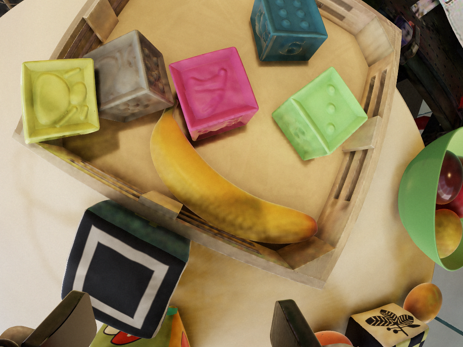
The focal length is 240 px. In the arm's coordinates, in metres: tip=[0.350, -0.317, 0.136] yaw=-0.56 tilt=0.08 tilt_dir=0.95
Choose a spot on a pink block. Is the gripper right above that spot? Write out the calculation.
Pink block: at (214, 98)
Going straight down, the gripper lands at: (193, 233)
Offset right in the picture: about 0.016 m
Offset up in the picture: about 0.109 m
Picture right, in the arm's axes = (cos(yaw), sin(yaw)) = (cos(-0.56), sin(-0.56)) = (0.847, -0.531)
Picture up, in the arm's axes = (-sin(yaw), cos(yaw)) = (0.531, 0.847)
Move = offset right * picture right + offset up * picture up = 0.016 * (0.847, -0.531) + 0.109 * (0.531, 0.847) = (0.071, 0.084) m
Goal = tip + move = (0.350, -0.317) + (0.071, 0.084) = (0.421, -0.233) m
Length of the move = sqrt(0.071^2 + 0.084^2) = 0.110 m
Lined up (within 0.02 m)? 0.110 >= 0.02, so no
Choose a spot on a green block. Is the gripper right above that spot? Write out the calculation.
Green block: at (331, 121)
Going straight down, the gripper lands at: (193, 233)
Offset right in the picture: about 0.109 m
Offset up in the picture: about 0.095 m
Picture right, in the arm's axes = (cos(yaw), sin(yaw)) = (cos(-0.56), sin(-0.56)) = (0.847, -0.531)
Picture up, in the arm's axes = (-sin(yaw), cos(yaw)) = (0.531, 0.847)
Move = offset right * picture right + offset up * picture up = 0.109 * (0.847, -0.531) + 0.095 * (0.531, 0.847) = (0.143, 0.023) m
Goal = tip + move = (0.350, -0.317) + (0.143, 0.023) = (0.493, -0.294) m
Length of the move = sqrt(0.143^2 + 0.023^2) = 0.145 m
Lined up (within 0.02 m)? 0.145 >= 0.02, so no
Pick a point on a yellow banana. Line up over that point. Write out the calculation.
Yellow banana: at (167, 148)
Going straight down, the gripper lands at: (193, 233)
Offset right in the picture: about -0.018 m
Offset up in the picture: about 0.075 m
Picture right, in the arm's axes = (cos(yaw), sin(yaw)) = (cos(-0.56), sin(-0.56)) = (0.847, -0.531)
Picture up, in the arm's axes = (-sin(yaw), cos(yaw)) = (0.531, 0.847)
Move = offset right * picture right + offset up * picture up = -0.018 * (0.847, -0.531) + 0.075 * (0.531, 0.847) = (0.025, 0.073) m
Goal = tip + move = (0.350, -0.317) + (0.025, 0.073) = (0.375, -0.244) m
Length of the move = sqrt(0.025^2 + 0.073^2) = 0.077 m
Lined up to begin with (within 0.02 m)? 0.077 >= 0.02, so no
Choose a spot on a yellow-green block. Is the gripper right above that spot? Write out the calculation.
Yellow-green block: at (55, 109)
Going straight down, the gripper lands at: (193, 233)
Offset right in the picture: about -0.089 m
Offset up in the picture: about 0.097 m
Picture right, in the arm's axes = (cos(yaw), sin(yaw)) = (cos(-0.56), sin(-0.56)) = (0.847, -0.531)
Picture up, in the arm's axes = (-sin(yaw), cos(yaw)) = (0.531, 0.847)
Move = offset right * picture right + offset up * picture up = -0.089 * (0.847, -0.531) + 0.097 * (0.531, 0.847) = (-0.024, 0.129) m
Goal = tip + move = (0.350, -0.317) + (-0.024, 0.129) = (0.326, -0.188) m
Length of the move = sqrt((-0.024)^2 + 0.129^2) = 0.131 m
Lined up (within 0.02 m)? 0.131 >= 0.02, so no
